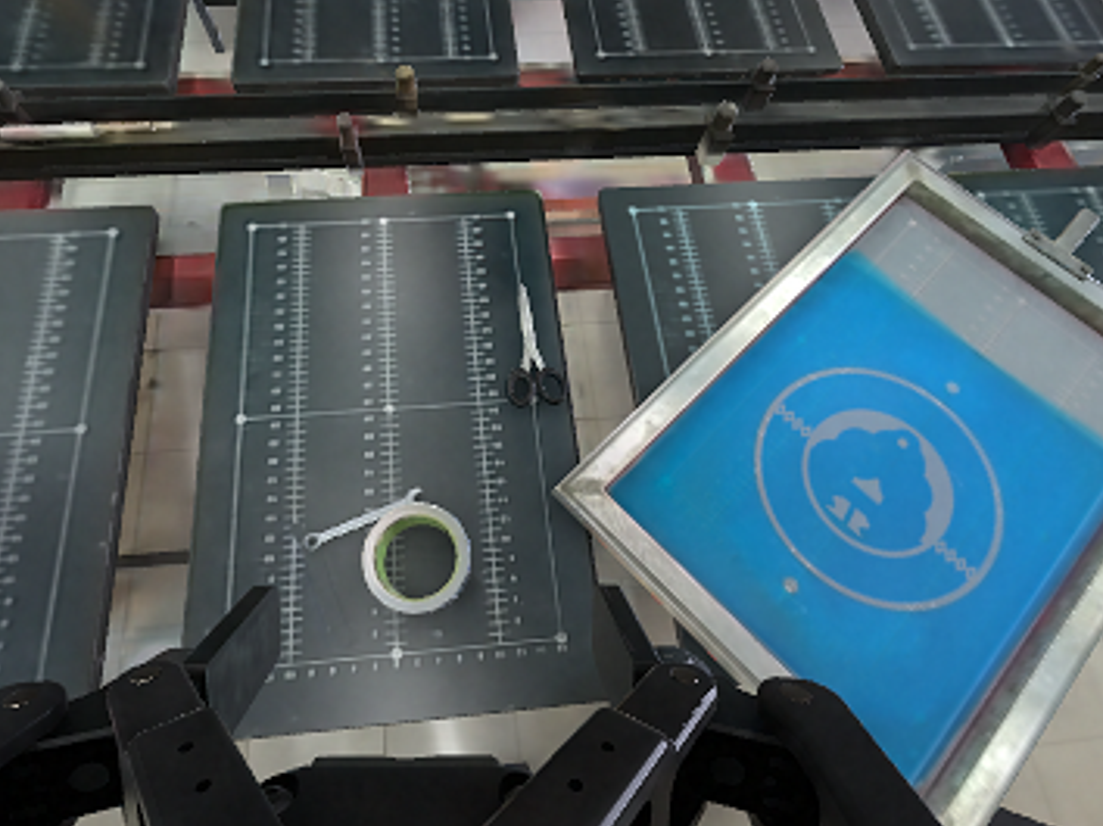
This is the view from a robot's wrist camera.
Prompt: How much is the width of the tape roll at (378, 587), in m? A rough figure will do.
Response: About 0.10 m.

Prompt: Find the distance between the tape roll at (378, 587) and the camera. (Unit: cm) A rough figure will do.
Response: About 48 cm.

